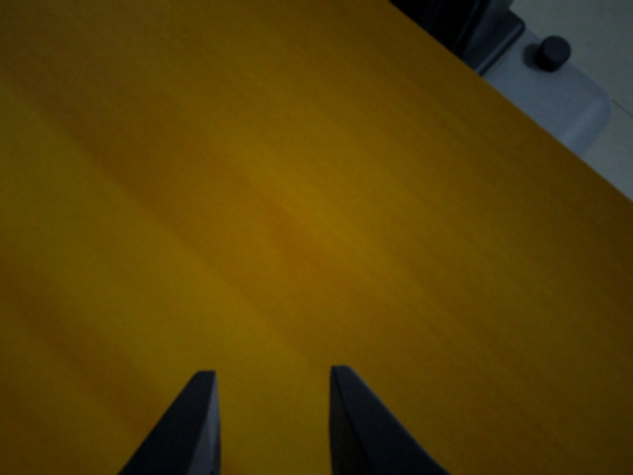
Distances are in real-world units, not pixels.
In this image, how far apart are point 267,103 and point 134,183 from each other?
0.231 ft

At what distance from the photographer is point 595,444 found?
0.30 meters

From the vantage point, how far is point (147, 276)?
307 mm

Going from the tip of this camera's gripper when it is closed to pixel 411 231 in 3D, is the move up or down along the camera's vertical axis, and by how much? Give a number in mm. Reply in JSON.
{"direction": "up", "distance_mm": 28}

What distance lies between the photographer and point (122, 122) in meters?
0.32

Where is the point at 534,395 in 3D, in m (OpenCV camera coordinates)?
(0.091, 0.066, 0.305)

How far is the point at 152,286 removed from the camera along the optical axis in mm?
306

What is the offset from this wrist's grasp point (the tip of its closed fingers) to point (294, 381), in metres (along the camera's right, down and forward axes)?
(-0.003, 0.035, 0.188)

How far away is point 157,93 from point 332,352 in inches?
5.54

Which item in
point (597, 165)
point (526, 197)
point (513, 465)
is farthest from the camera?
point (597, 165)

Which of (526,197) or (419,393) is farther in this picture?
(526,197)

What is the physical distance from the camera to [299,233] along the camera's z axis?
31.5cm

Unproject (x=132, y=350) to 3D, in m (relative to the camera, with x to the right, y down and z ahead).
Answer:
(-0.077, 0.047, 0.299)

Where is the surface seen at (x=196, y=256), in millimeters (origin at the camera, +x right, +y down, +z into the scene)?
(-52, 8, 310)

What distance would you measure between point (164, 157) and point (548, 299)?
0.18 meters

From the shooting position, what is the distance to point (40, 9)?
332 mm

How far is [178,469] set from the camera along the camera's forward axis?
0.07m

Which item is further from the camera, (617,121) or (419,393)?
(617,121)

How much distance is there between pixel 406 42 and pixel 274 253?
118 mm

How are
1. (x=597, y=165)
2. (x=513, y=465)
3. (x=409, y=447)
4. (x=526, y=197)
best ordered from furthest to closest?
1. (x=597, y=165)
2. (x=526, y=197)
3. (x=513, y=465)
4. (x=409, y=447)

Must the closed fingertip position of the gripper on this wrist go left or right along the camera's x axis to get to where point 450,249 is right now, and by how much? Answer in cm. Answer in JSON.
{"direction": "right", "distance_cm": 6.5}

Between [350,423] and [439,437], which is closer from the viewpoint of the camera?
[350,423]

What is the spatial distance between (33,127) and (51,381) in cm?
11.3

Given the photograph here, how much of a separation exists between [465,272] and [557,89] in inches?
28.27

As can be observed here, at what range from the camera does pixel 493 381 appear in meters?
0.30

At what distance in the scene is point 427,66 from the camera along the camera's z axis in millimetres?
336

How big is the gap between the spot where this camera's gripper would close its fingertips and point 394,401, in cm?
19.7
